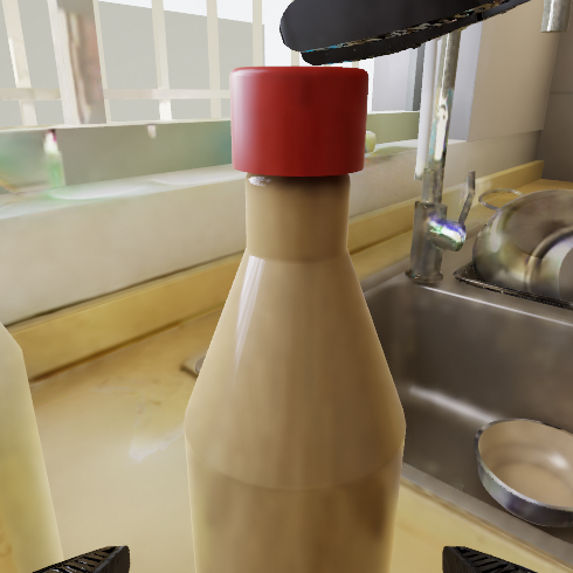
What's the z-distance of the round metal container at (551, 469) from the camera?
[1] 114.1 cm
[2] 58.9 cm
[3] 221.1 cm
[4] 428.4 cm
2
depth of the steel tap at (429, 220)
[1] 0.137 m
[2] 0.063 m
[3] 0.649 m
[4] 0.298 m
3
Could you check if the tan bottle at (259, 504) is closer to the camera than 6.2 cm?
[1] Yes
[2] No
2
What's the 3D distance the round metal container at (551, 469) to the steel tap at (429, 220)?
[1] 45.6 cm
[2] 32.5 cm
2
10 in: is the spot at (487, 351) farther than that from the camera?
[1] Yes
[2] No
1
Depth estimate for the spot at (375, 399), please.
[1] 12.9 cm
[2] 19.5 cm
1
